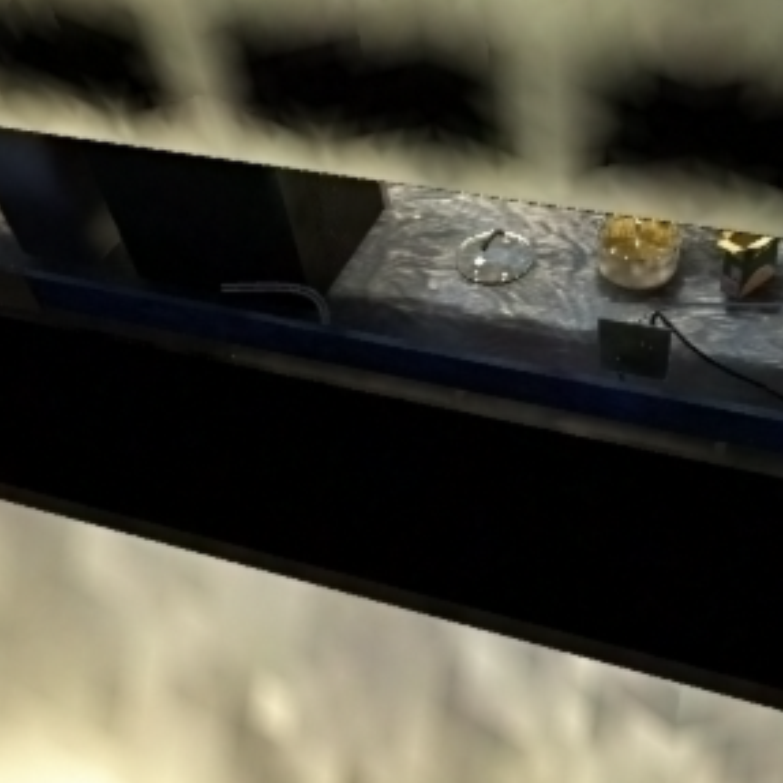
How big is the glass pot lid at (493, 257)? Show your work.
Real size ≈ 16.5 cm
Opposite edges: (455, 257), (534, 257)
Size in the image = 534 - 455 = 79 px
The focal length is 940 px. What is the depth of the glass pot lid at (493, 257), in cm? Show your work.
Distance = focal length · real size / size in the image = 940 · 16.5 / 79 = 196.3 cm
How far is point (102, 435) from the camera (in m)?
2.241
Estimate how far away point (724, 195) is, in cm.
122.5
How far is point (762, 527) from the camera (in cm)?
169.3
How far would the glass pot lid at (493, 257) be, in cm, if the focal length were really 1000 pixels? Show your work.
Distance = focal length · real size / size in the image = 1000 · 16.5 / 79 = 208.9 cm
